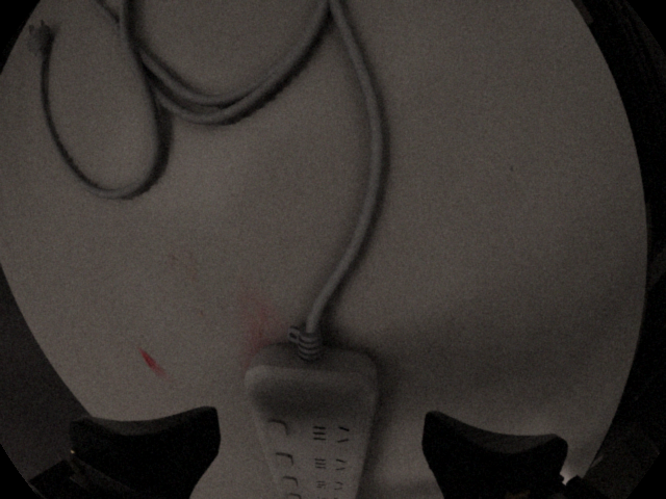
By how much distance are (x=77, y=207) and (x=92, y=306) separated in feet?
0.275

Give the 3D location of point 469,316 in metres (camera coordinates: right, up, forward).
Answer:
(0.077, -0.038, 0.132)

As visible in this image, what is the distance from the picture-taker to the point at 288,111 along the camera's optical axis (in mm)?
110

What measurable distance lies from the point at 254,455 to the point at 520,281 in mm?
260

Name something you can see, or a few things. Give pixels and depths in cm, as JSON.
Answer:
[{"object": "white power strip", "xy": [307, 386], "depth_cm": 11.9}, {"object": "gray power cord", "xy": [372, 103], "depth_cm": 10.1}]

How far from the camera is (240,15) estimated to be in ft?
0.310

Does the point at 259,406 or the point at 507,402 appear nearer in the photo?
the point at 259,406

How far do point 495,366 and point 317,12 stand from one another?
22.7 cm

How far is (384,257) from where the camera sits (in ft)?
0.414

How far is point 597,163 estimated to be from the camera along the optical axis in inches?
3.92

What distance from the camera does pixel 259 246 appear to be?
0.129m

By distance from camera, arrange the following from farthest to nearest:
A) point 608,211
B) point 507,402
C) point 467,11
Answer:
1. point 507,402
2. point 608,211
3. point 467,11

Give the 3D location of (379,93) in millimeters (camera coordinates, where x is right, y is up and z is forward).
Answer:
(21, 71, 105)

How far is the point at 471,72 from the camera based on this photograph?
0.318 ft

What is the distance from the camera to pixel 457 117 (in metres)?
0.105

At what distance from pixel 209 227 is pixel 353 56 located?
0.109m

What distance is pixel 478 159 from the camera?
0.109m

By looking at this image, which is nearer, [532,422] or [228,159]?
[228,159]
